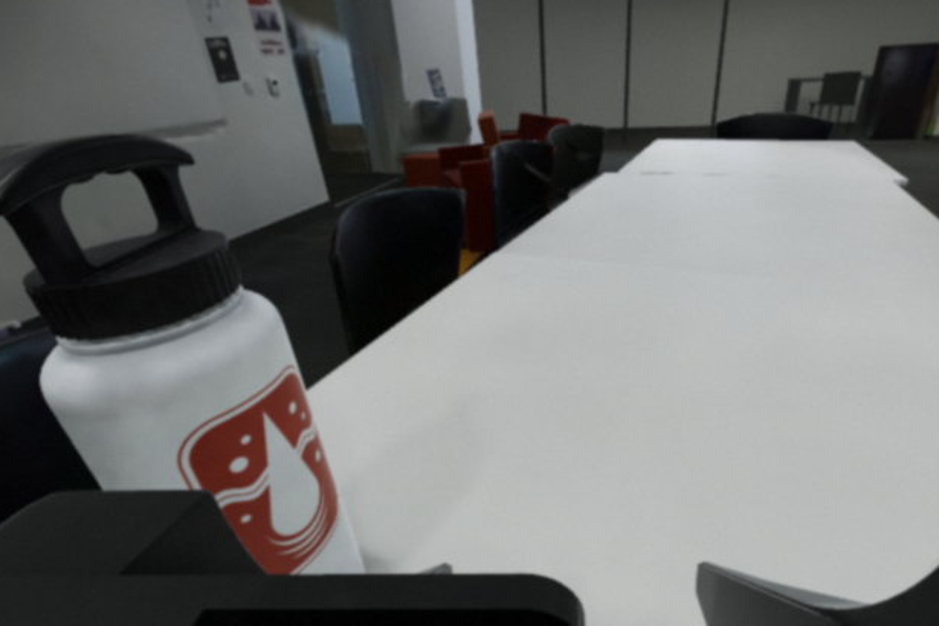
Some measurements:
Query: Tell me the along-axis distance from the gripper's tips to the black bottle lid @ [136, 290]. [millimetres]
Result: about 52 millimetres
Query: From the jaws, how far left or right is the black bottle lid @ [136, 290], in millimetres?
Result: left by 162 millimetres
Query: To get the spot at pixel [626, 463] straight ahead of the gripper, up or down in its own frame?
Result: down
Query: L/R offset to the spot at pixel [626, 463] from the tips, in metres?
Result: right by 0.059 metres
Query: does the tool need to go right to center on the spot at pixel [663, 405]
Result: yes
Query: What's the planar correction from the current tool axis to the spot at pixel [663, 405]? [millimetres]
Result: right by 105 millimetres / down by 119 millimetres
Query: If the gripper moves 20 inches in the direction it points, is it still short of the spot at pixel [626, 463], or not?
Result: no
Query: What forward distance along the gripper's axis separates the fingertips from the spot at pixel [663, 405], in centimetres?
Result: about 28.9 centimetres
